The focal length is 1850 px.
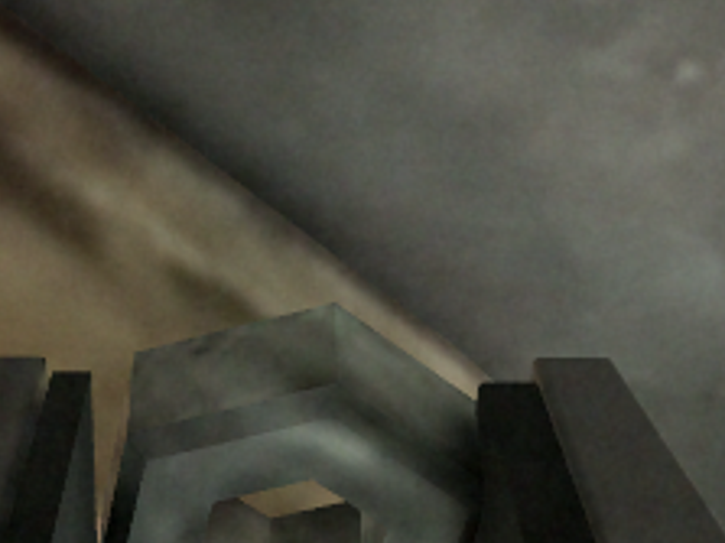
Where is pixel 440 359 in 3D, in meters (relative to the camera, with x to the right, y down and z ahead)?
(0.007, 0.008, 0.177)

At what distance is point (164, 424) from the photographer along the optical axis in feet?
0.29

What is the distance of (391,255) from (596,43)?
28mm

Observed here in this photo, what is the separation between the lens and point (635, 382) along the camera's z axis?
186mm

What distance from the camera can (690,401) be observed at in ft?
0.62

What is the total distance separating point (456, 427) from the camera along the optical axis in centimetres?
9.4

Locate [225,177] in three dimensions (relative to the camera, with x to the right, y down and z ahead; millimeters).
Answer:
(-12, -8, 167)

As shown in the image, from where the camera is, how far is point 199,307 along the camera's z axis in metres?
0.15

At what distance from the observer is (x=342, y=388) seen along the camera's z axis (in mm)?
89

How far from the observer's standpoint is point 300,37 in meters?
0.16

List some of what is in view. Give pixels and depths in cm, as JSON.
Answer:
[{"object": "metal hex nut", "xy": [180, 508], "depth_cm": 9.2}]

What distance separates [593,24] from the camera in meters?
0.16
